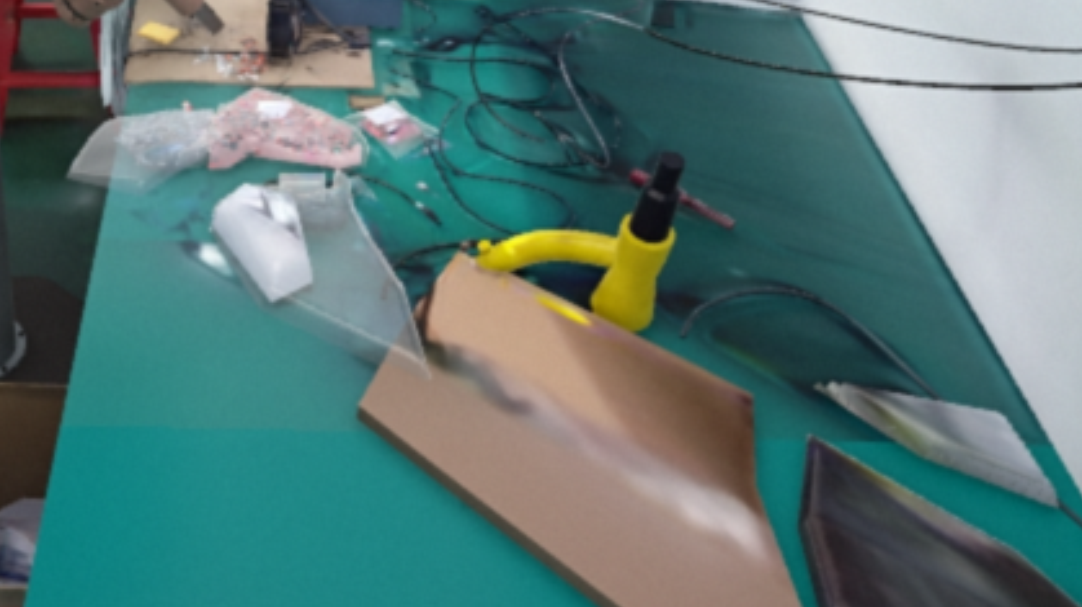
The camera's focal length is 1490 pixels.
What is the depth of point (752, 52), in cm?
269.1
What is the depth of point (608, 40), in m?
2.683
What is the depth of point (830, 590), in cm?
167.7
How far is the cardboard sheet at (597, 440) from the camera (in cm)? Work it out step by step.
True size ≈ 61.0 cm
Edge pixels: (418, 303), (797, 595)
Size in the image = √((797 - 418)² + (595 - 303)²) = 478 px
Depth = focal length × true size / size in the image = 1490 × 61.0 / 478 = 190.1 cm
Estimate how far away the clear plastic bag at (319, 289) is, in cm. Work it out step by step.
True size ≈ 17.4 cm
Edge pixels: (270, 314), (384, 257)
Size in the image = √((384 - 270)² + (314 - 257)²) = 127 px
Depth = focal length × true size / size in the image = 1490 × 17.4 / 127 = 204.1 cm
